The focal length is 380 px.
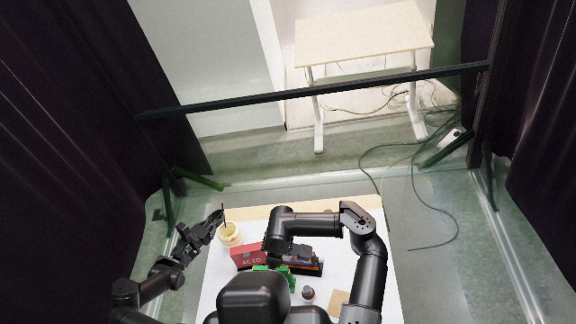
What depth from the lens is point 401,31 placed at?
2.41 metres

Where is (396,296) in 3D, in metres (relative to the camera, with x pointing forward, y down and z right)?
(1.434, 0.508, 0.410)

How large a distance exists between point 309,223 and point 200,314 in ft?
2.38

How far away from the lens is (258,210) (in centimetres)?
186.1

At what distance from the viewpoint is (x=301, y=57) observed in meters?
2.44

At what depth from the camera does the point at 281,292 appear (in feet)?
2.80

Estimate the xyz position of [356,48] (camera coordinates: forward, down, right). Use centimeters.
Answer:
(238.3, -71.5, 43.2)

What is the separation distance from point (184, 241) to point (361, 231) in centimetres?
74.6

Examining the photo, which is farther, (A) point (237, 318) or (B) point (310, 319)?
(B) point (310, 319)

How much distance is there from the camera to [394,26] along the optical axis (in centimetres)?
246.2

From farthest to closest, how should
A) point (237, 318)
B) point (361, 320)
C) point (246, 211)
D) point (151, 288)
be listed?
1. point (246, 211)
2. point (151, 288)
3. point (361, 320)
4. point (237, 318)

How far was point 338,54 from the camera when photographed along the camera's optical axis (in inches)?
93.54

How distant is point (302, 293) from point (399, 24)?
1842 millimetres

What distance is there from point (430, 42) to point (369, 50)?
359mm

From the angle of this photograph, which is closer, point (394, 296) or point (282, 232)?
point (282, 232)

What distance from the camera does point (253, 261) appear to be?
5.283 ft

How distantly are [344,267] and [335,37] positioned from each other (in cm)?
158.8

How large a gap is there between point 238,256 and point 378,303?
0.76 metres

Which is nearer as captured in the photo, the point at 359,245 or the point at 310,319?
the point at 310,319

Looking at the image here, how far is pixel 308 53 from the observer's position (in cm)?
245.1

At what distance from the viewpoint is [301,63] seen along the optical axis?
7.841 feet

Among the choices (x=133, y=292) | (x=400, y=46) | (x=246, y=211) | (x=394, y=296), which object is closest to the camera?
(x=133, y=292)

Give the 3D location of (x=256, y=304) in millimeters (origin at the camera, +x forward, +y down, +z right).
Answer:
(806, 303, -68)
